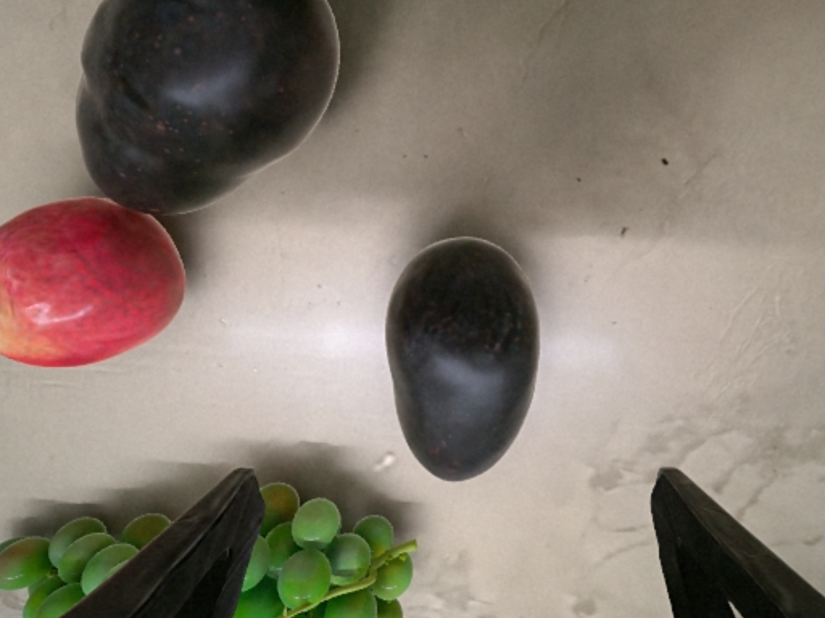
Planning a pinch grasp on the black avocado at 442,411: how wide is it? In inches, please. Something like 2.0 in.
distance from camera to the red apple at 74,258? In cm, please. The red apple at 74,258 sits about 12.8 cm away.
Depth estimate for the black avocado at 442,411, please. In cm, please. 13.8 cm.
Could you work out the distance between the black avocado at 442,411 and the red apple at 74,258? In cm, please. Just about 12.0 cm.
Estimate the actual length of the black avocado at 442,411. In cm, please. Around 8.5 cm, longest side.
